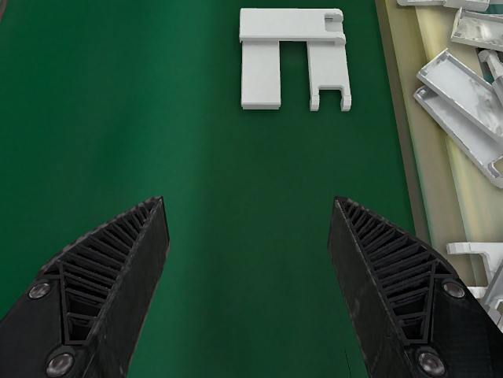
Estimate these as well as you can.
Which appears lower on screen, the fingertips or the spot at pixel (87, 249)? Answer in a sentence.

The spot at pixel (87, 249) is lower in the photo.

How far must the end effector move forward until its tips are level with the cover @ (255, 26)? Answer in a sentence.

The axial distance from the jaws to the cover @ (255, 26) is 9.0in.

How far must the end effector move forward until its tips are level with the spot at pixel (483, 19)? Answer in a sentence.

The axial distance from the jaws to the spot at pixel (483, 19) is 8.6in.

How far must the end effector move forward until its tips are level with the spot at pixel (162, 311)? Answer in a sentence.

The axial distance from the jaws to the spot at pixel (162, 311) is 1.6in.

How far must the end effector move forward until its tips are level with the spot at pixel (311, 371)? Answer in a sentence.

The axial distance from the jaws to the spot at pixel (311, 371) is 0.4in.

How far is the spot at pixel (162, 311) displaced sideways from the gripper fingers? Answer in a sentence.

Lining my fingers up with the spot at pixel (162, 311) takes a sideways move of 2.7in left.

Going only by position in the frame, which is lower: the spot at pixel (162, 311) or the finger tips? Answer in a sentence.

The spot at pixel (162, 311) is lower in the frame.

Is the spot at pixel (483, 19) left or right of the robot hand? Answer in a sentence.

Relative to the end effector, the spot at pixel (483, 19) falls on the right.

